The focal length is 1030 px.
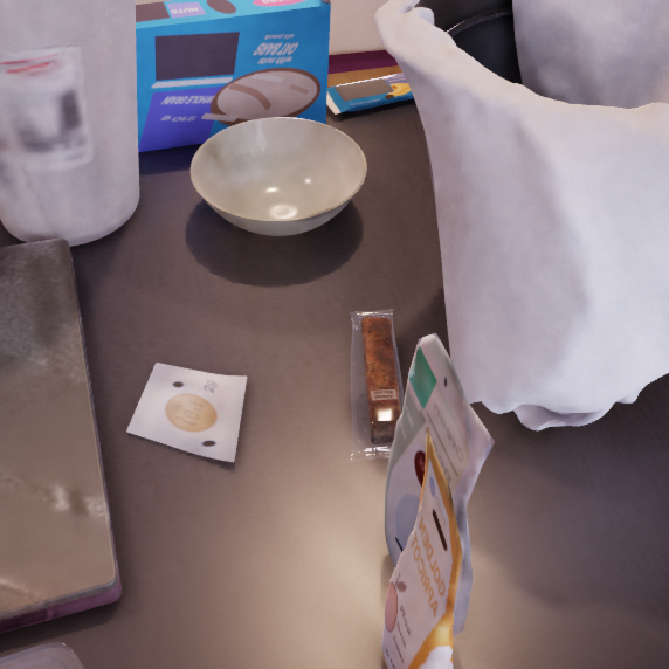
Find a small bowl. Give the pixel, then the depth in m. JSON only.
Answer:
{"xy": [302, 177], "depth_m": 1.033}

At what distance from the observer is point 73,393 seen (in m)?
0.812

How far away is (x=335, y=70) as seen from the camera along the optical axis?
2.637 metres

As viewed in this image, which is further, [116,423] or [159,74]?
[159,74]

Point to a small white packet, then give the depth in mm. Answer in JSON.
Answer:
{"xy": [174, 405], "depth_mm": 831}

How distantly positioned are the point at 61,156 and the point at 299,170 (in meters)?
0.248

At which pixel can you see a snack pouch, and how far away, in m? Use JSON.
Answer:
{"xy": [414, 611], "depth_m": 0.591}

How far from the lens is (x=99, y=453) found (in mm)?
775

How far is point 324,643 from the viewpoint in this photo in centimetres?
68.7

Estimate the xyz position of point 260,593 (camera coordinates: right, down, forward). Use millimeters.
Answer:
(-51, 179, 714)

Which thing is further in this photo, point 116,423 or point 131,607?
point 116,423

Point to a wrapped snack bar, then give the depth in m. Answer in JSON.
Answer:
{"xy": [373, 330], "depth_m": 0.867}

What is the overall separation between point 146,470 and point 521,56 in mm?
455

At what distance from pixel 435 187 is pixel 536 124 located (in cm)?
13.2

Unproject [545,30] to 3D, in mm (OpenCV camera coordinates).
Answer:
(171, -246, 834)

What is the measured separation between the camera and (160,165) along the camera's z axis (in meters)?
1.071

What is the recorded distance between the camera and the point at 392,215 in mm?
1012

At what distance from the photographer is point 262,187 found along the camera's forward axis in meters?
1.029

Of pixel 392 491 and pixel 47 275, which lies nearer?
pixel 392 491

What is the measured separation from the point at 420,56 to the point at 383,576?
1.177 feet

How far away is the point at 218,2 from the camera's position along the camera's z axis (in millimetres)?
1014

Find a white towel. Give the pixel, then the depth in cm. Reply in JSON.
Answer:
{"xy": [608, 230], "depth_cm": 64.8}
